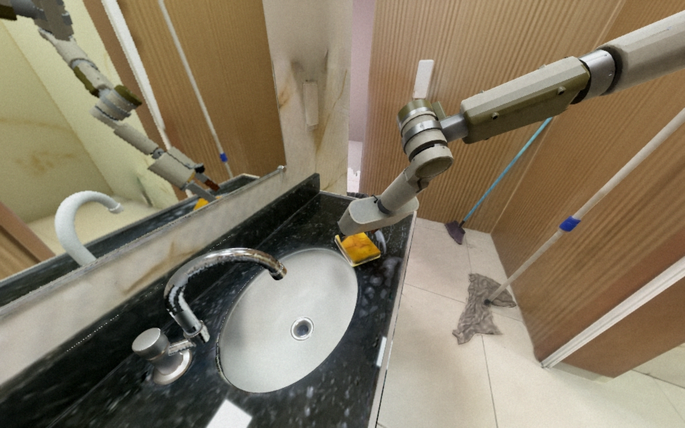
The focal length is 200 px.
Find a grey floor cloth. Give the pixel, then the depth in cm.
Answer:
[477, 323], 118.7 cm

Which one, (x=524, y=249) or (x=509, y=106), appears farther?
(x=524, y=249)

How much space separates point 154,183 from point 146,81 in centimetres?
14.3

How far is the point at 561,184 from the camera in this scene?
3.903 feet

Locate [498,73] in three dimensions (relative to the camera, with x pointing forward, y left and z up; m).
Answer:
(1.377, -1.077, 0.971)

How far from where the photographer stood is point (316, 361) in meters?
0.428

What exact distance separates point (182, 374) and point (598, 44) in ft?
7.524

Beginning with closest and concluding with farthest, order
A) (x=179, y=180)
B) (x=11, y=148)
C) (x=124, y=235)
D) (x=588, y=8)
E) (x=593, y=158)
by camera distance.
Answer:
(x=11, y=148) < (x=124, y=235) < (x=179, y=180) < (x=593, y=158) < (x=588, y=8)

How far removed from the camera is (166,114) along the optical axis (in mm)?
309

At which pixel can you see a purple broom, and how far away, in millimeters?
(451,227), 1923 millimeters

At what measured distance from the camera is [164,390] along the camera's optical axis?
0.292 m

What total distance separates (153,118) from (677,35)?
0.596 meters

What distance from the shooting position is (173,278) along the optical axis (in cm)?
23.4

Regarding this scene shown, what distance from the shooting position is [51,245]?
23.6 centimetres

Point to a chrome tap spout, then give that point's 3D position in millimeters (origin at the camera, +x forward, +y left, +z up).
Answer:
[178,305], at (250, 206, -115)

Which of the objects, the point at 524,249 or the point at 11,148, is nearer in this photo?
the point at 11,148

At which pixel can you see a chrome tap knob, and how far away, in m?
[144,342], 0.267 m

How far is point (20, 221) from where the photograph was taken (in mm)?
213

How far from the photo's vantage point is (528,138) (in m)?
1.479

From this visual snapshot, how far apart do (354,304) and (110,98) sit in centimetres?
53.9

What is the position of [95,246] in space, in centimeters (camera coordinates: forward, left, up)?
(27.0, 33.4, -4.4)
